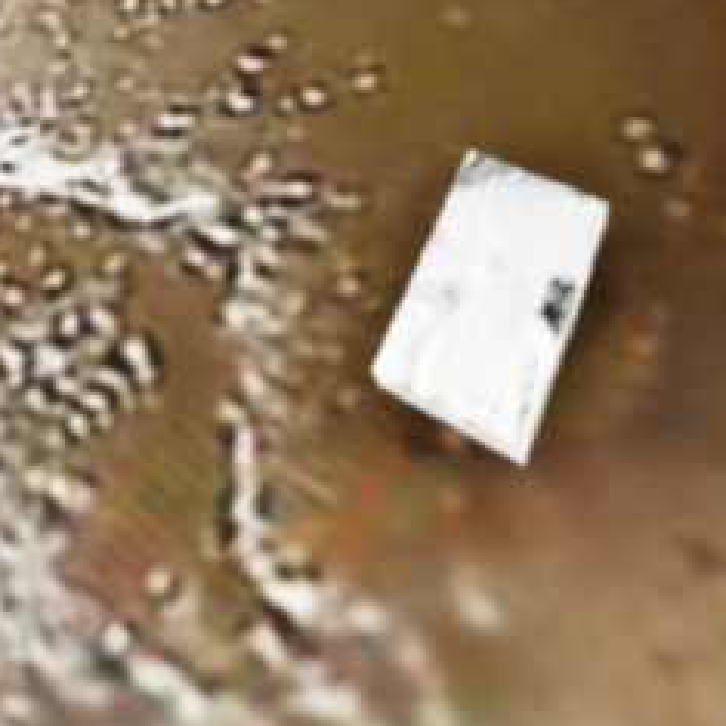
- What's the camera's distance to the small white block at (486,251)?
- 13.4 cm.
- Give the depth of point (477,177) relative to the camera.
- 13.9 cm.
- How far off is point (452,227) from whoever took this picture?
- 13.7 cm.
